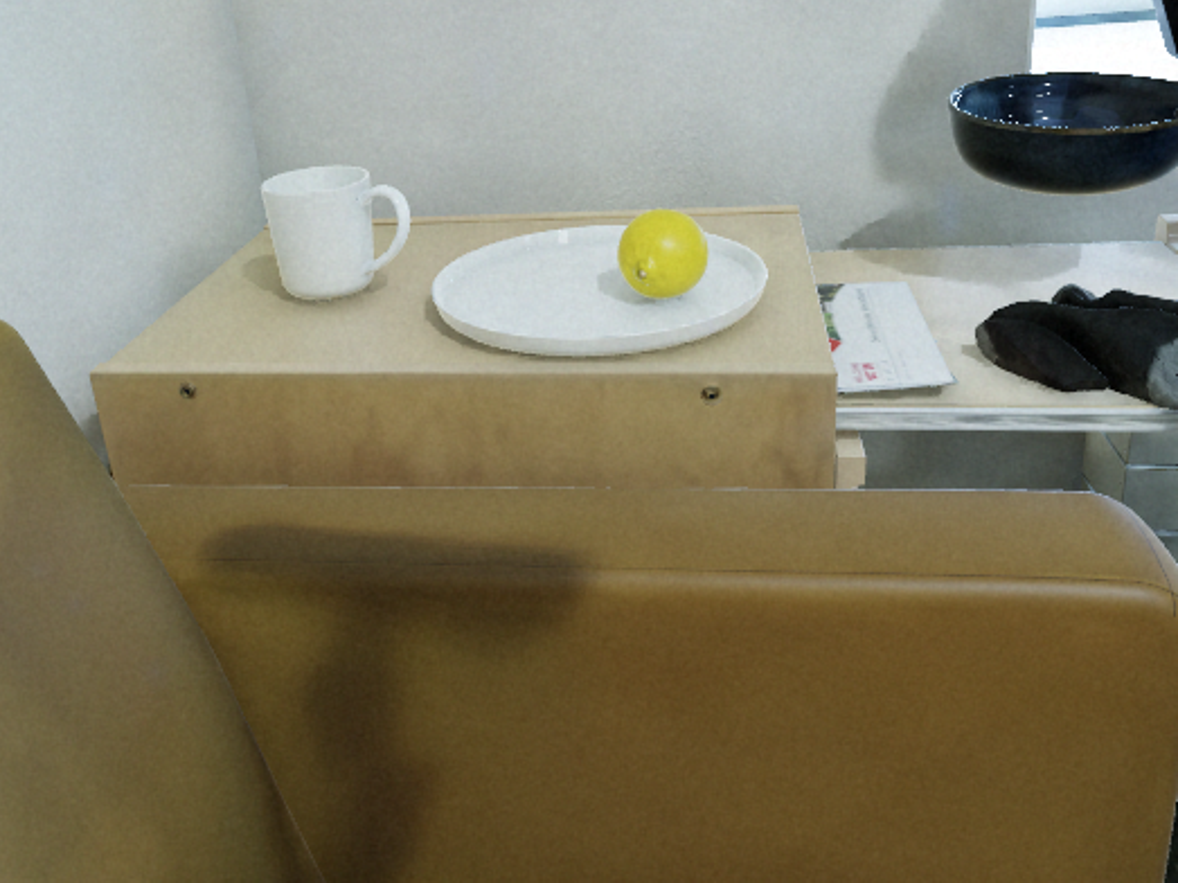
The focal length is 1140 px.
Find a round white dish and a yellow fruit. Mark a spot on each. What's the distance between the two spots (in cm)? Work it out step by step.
Round white dish: at (525, 296), depth: about 92.0 cm
Yellow fruit: at (663, 269), depth: about 85.1 cm
Difference across the image: about 10.0 cm
Depth difference = 92.0 - 85.1 = 6.9 cm
Straight-line distance = sqrt(difference across the image^2 + depth difference^2) = sqrt(10.0^2 + 6.9^2) = 12.1 cm
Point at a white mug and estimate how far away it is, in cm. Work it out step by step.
Location: (302, 201)
Edge pixels: (272, 244), (409, 214)
Size in pixels = sqrt((409 - 272)^2 + (244 - 214)^2) = 140 px
True size: about 12.0 cm
Depth = focal length * true size / size in pixels = 1140 * 12.0 / 140 = 97.7 cm
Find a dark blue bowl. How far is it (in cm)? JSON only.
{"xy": [1129, 149], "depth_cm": 81.6}
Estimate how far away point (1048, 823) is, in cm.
62.7
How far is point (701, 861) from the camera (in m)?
0.691
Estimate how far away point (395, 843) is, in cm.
74.0
